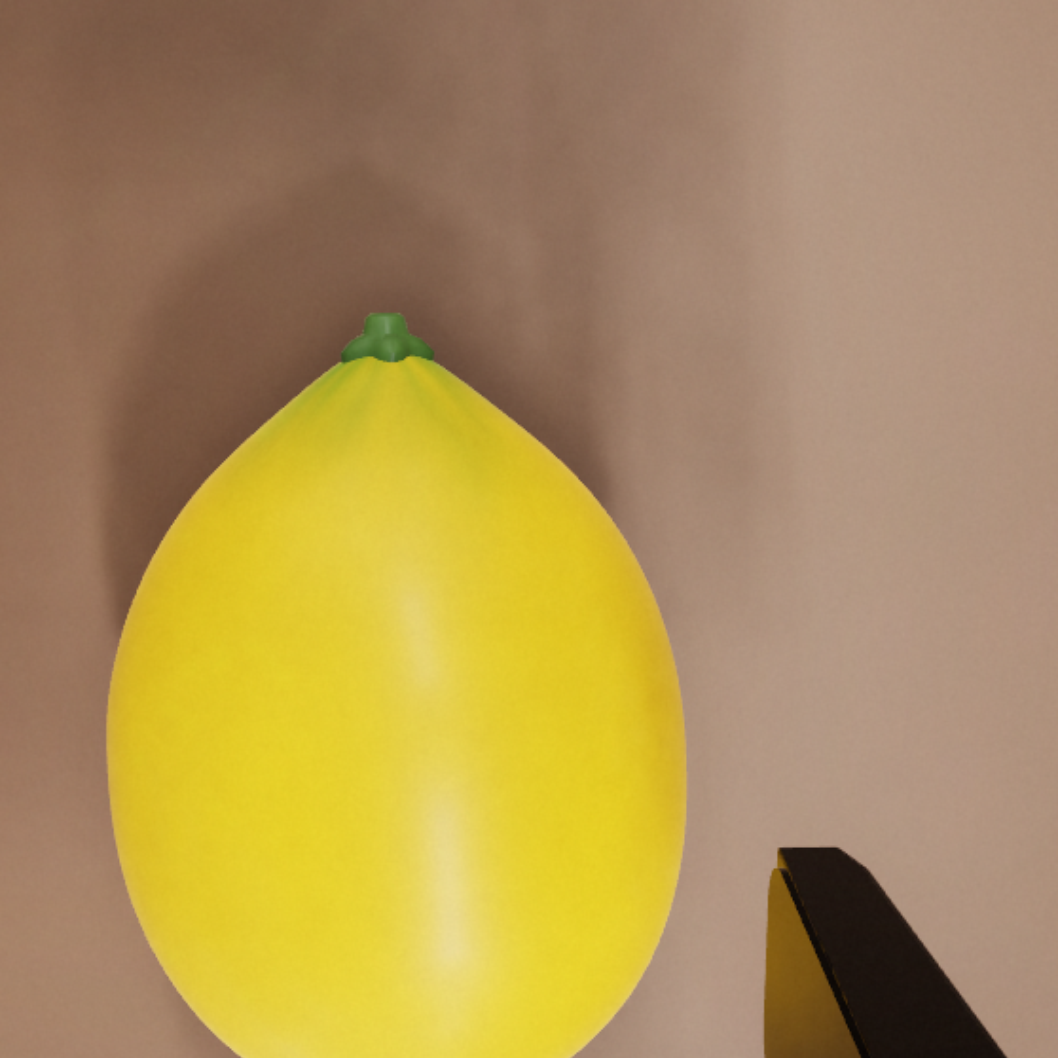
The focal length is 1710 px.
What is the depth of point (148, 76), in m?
0.214
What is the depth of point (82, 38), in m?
0.213
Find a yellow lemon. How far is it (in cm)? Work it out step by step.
Pixel: (374, 782)
Endpoints: (168, 530), (633, 990)
Size in pixels = sqrt((633 - 168)^2 + (990 - 530)^2) = 654 px
Real size ≈ 6.9 cm
Distance from the camera = focal length * real size / size in pixels = 1710 * 6.9 / 654 = 18.0 cm
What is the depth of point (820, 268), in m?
0.217
